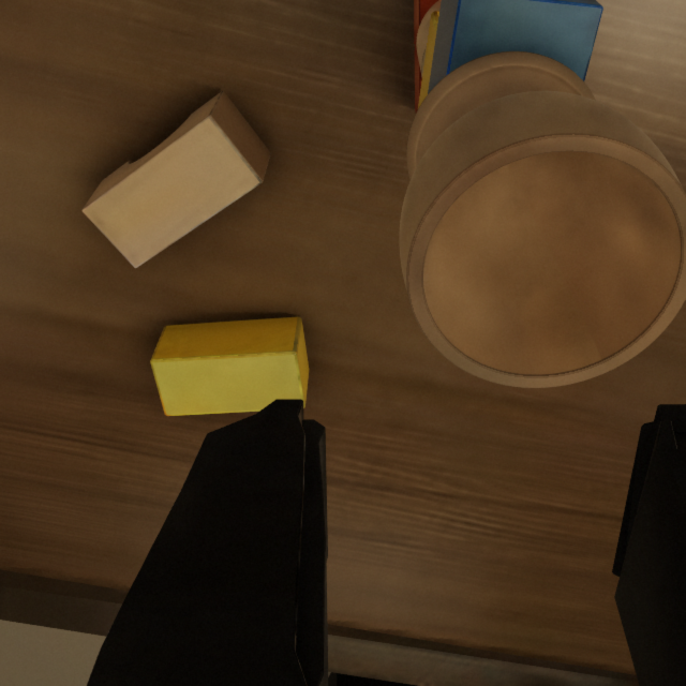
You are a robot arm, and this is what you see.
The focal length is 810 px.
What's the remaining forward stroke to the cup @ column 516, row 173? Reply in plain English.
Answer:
Around 79 mm forward.
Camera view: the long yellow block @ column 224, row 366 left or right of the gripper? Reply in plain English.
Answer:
Left.
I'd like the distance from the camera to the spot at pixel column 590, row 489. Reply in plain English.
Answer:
About 399 mm.
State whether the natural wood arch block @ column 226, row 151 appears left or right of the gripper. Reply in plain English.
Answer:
Hmm, left.
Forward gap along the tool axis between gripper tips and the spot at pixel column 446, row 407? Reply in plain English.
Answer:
223 mm from the fingertips.
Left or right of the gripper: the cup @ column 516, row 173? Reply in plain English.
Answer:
Hmm, right.
